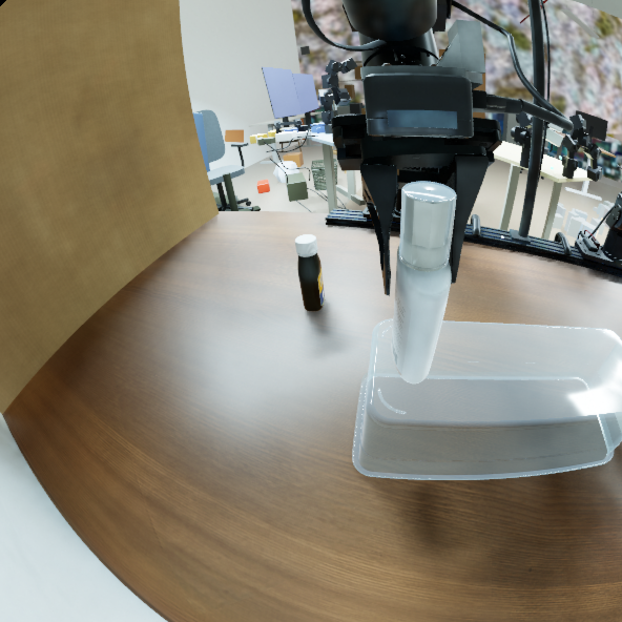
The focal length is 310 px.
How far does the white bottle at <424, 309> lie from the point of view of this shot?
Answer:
16.4 cm
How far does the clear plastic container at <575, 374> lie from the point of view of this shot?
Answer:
19.8 cm
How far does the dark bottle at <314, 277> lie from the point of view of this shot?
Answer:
42.0 cm
